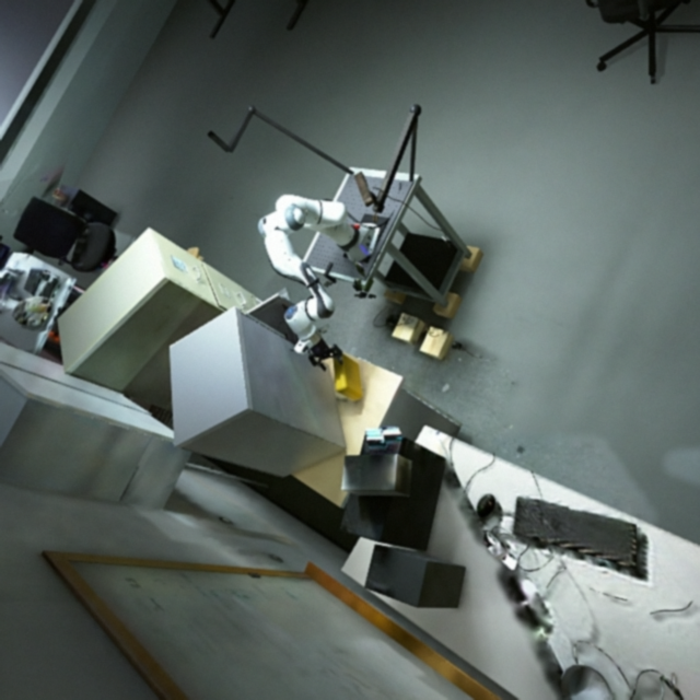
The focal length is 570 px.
Query: Compare the depth of the surface at column 396, row 349 and the surface at column 152, row 569. Which is farther?
Result: the surface at column 396, row 349
Query: the depth at the surface at column 430, row 296?
Result: about 353 centimeters
Query: The dark grey box near column 410, row 571 — depth?
Result: about 202 centimeters
Query: Tell me how far into the scene the keyboard near column 532, row 525 sits, measured from the camera.
Result: about 219 centimeters
Query: From the camera's viewpoint, is the surface at column 127, row 312 closer in than the surface at column 399, row 490?
Result: nope
